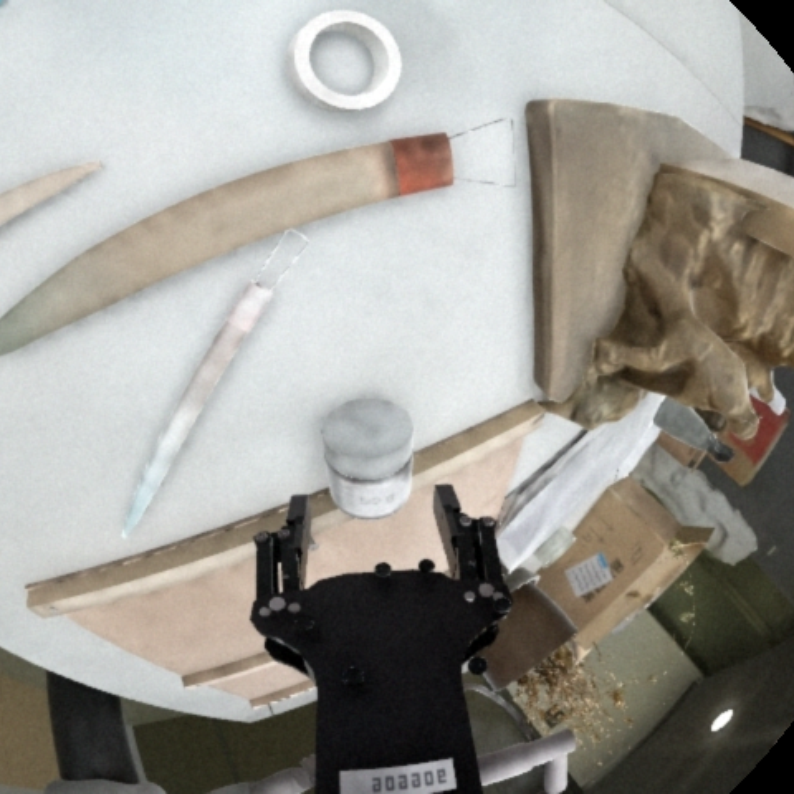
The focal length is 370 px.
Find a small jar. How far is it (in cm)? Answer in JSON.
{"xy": [382, 495], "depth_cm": 19.8}
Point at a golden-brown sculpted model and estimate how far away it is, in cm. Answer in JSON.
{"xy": [659, 272], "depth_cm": 20.9}
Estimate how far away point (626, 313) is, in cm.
24.4
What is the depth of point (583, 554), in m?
0.75
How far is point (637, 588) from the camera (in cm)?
61.9
